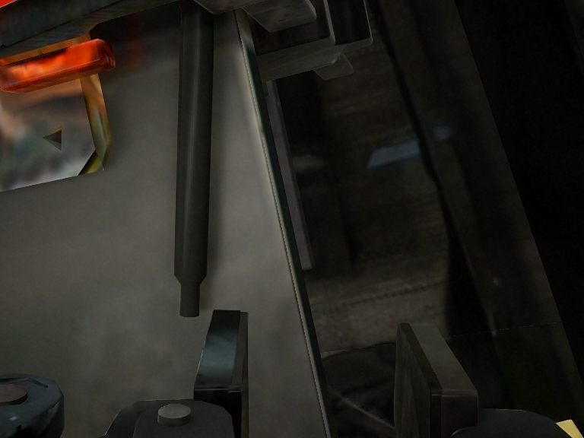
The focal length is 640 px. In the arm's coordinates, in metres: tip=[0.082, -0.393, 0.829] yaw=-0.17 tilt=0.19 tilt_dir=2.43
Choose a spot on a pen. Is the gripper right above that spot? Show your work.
Pen: at (198, 101)
Where the gripper would land: (391, 183)
Error right in the image ≈ -0.045 m
Error up in the image ≈ 0.057 m
Image right, in the arm's axes = (cos(yaw), sin(yaw)) = (cos(-0.17), sin(-0.17)) = (0.986, -0.169)
Image up, in the arm's axes = (-sin(yaw), cos(yaw)) = (0.169, 0.986)
Move = error right · image right + error up · image up = -0.045 · (0.986, -0.169) + 0.057 · (0.169, 0.986) = (-0.035, 0.064) m
Goal = tip + move = (0.082, -0.393) + (-0.035, 0.064) = (0.047, -0.329) m
Distance to move = √((-0.035)² + 0.064²) = 0.073 m
Lined up (within 0.02 m)? 0.073 ≥ 0.02, so no
